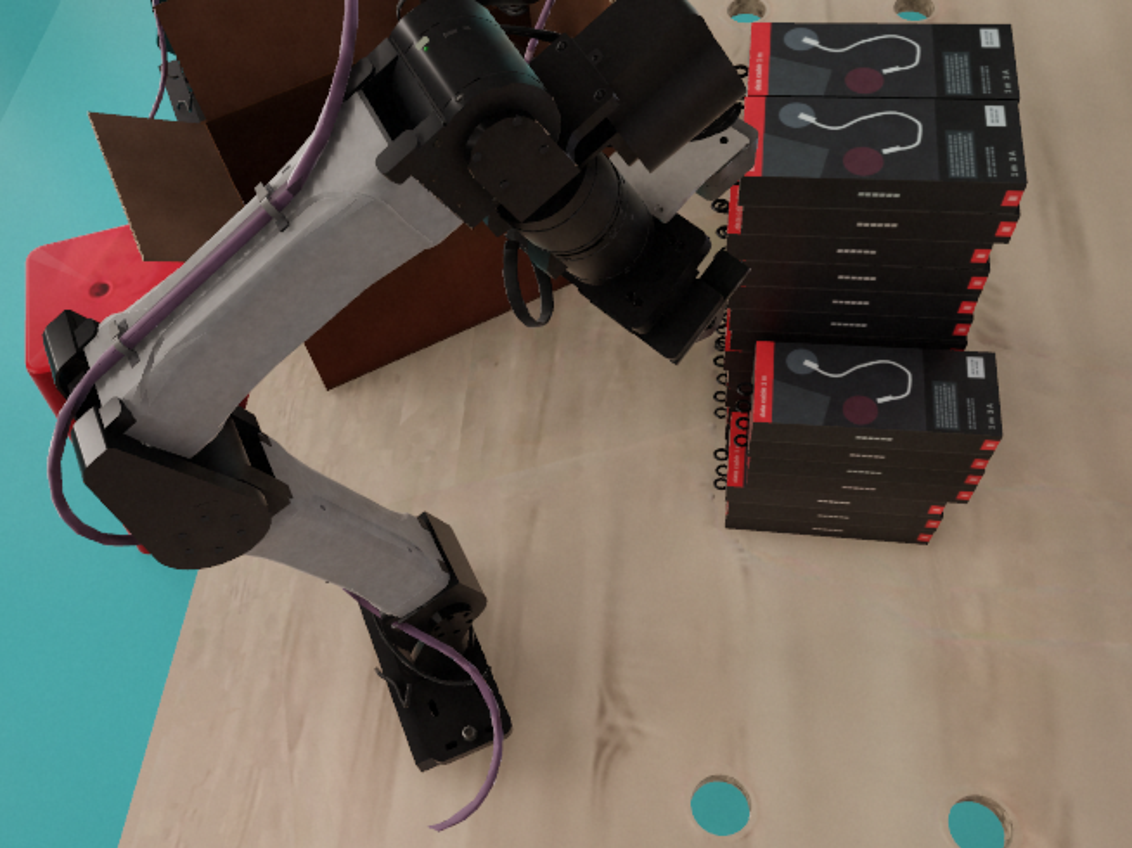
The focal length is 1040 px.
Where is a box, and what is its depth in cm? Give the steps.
Location: (971, 47)
Edge pixels: (747, 57), (1015, 64)
Apparent size = √((1015 − 747)² + (64 − 57)²) = 268 px
Physical size ≈ 18.1 cm
Distance = focal length × physical size / apparent size = 1040 × 18.1 / 268 = 70.2 cm
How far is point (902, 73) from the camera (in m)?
0.721
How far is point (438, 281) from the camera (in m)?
1.023
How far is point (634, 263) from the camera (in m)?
0.574
